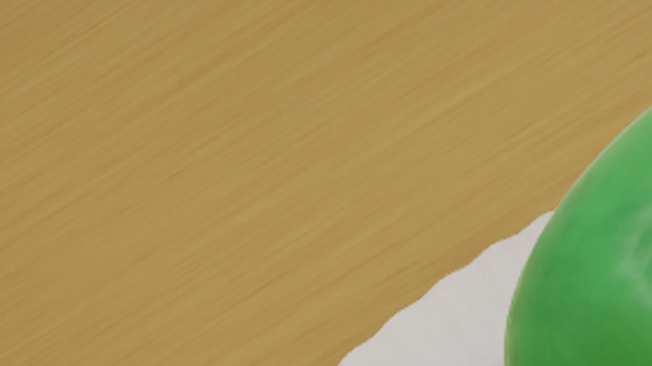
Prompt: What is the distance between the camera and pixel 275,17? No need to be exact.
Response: 25 inches.

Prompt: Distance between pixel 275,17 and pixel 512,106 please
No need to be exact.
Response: 3 inches.

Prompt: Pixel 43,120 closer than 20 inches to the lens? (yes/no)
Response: No.

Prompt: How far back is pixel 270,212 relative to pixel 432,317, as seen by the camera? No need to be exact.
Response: 3 inches.

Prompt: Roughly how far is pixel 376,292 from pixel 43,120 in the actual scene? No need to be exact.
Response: 5 inches.

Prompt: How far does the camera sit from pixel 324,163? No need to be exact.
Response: 24 inches.

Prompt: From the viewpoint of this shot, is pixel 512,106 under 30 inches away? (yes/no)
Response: Yes.

